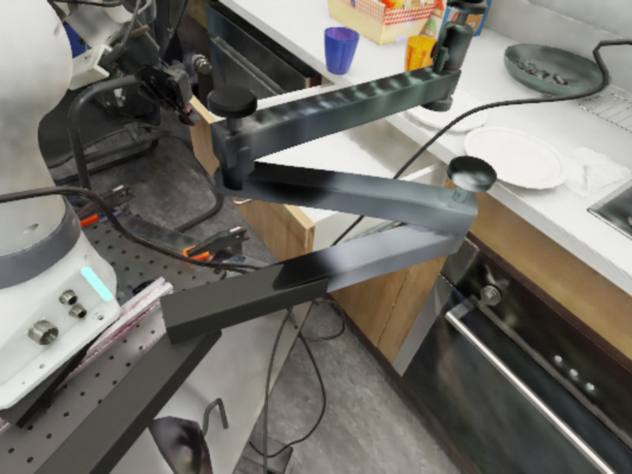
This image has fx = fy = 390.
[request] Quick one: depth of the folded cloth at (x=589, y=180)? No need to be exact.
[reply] approx. 67 cm
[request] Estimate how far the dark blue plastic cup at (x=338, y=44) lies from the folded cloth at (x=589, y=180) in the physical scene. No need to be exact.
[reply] approx. 55 cm
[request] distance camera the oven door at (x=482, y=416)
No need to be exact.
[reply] approx. 91 cm
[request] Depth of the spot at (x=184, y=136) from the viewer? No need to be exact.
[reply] approx. 148 cm
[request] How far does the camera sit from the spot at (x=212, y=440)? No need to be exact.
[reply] approx. 47 cm
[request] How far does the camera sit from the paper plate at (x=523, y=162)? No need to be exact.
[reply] approx. 68 cm
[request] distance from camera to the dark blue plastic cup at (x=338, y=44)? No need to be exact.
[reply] approx. 81 cm
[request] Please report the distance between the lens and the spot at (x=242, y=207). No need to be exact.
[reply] approx. 79 cm
